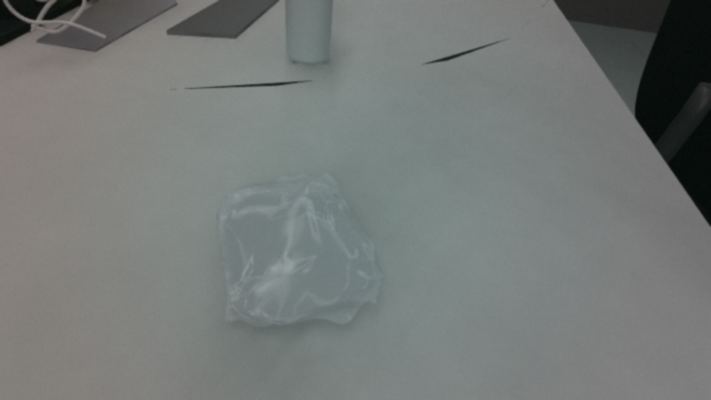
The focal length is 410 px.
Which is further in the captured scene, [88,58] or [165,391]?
[88,58]

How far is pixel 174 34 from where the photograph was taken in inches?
25.70

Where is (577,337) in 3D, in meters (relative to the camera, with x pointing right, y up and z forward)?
(0.160, -0.099, 0.296)

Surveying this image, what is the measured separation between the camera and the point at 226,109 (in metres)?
0.493

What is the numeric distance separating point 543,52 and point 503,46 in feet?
0.245

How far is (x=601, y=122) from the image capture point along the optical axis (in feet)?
1.832

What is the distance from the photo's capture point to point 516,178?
0.440 meters

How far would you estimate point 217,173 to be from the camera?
40.0 cm

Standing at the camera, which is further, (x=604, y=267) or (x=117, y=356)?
(x=604, y=267)

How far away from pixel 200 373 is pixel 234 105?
0.341 metres

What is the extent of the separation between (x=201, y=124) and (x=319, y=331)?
0.295m

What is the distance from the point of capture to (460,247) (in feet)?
1.161

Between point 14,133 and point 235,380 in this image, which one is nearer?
point 235,380

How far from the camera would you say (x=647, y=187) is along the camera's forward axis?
45.0 centimetres

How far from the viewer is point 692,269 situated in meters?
0.359

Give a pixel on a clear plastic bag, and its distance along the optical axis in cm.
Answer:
[318, 262], 29.6 cm

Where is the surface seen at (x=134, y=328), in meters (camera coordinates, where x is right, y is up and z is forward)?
(-0.146, -0.085, 0.270)

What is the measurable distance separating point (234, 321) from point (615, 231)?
0.351m
